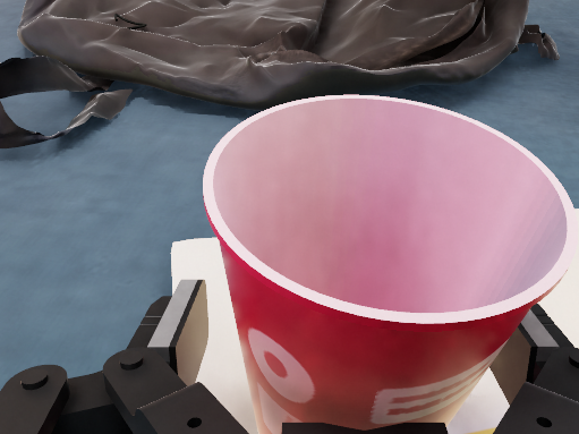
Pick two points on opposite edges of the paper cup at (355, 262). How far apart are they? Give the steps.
Real size ≈ 6.6 cm
Edges: (225, 274), (577, 244)
Size in pixels = √((577 − 225)² + (274 − 244)²) = 353 px
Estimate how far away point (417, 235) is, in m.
0.155
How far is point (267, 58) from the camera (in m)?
0.380
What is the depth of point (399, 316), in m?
0.081
